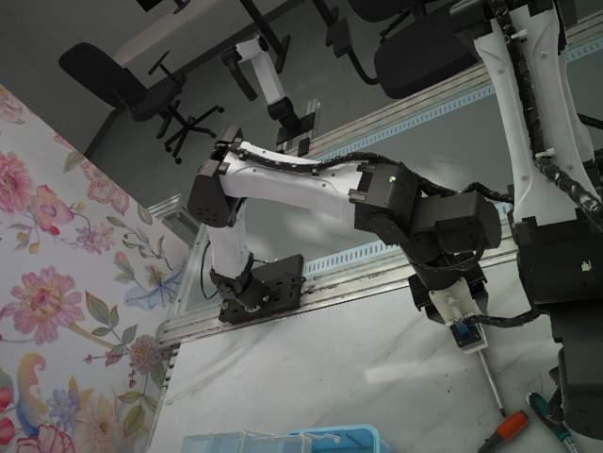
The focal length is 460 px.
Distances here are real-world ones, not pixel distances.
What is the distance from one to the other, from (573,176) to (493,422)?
38.7cm

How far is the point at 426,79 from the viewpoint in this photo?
1.72 meters

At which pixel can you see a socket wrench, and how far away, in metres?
(537, 400), 0.574 metres

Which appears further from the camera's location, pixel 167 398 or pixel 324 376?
pixel 167 398

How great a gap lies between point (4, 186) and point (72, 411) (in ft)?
1.51

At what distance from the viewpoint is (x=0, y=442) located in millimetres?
779

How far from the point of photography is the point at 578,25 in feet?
3.25

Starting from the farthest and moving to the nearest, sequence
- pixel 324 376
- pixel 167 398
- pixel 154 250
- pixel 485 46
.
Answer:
1. pixel 154 250
2. pixel 167 398
3. pixel 324 376
4. pixel 485 46

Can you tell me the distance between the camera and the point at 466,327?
565mm

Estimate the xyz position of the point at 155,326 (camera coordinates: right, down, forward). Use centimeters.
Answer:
(-35.6, 24.3, 113.0)

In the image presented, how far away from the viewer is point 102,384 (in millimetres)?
965

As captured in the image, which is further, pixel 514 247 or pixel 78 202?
pixel 78 202

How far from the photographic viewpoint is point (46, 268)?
938mm

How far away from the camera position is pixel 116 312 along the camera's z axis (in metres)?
1.05

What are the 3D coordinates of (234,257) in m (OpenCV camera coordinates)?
(-0.116, 0.053, 0.798)

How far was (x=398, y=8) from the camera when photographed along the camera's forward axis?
195.5 centimetres

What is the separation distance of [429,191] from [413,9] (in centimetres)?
173.3

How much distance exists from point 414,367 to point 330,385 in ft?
0.49
